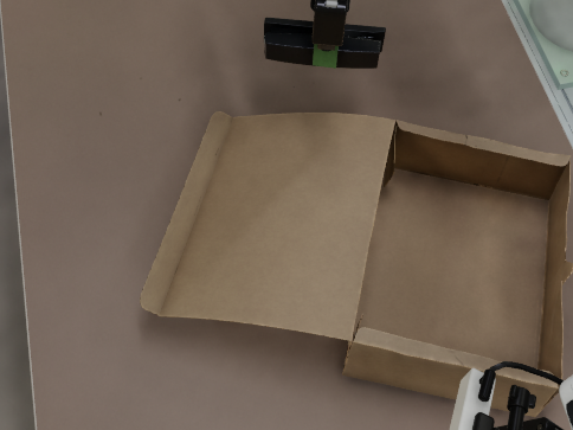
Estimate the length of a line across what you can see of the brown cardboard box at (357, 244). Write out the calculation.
Physical size ~ 38.8 cm
Opposite edges: (175, 207), (562, 287)
Size in pixels = sqrt((562 - 175)**2 + (287 - 207)**2) = 395 px
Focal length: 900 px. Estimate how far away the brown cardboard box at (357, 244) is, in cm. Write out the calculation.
Distance = focal length * physical size / size in pixels = 900 * 38.8 / 395 = 88.4 cm
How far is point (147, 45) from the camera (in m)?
1.045
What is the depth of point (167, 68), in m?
1.030
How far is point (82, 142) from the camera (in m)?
0.963
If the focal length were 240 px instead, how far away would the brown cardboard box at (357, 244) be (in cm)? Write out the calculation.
Distance = focal length * physical size / size in pixels = 240 * 38.8 / 395 = 23.6 cm
